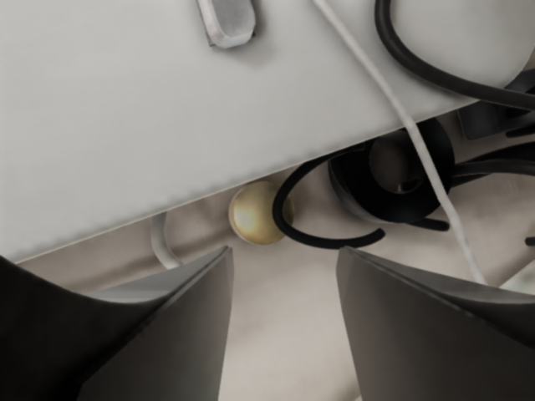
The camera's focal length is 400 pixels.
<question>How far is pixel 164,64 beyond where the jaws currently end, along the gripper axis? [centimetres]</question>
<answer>~5.6 centimeters</answer>
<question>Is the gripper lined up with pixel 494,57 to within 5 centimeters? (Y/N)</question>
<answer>N</answer>
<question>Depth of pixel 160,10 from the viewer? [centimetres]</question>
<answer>~13.8 centimeters</answer>
